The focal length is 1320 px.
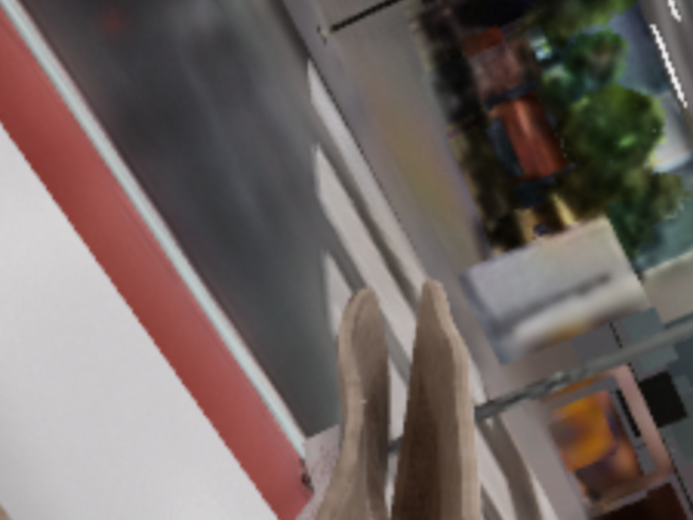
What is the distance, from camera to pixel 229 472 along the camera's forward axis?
1.626ft

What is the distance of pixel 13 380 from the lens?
1.191 ft

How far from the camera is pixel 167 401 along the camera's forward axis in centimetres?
46.6

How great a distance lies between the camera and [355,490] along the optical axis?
0.713 ft

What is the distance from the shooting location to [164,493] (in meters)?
0.429
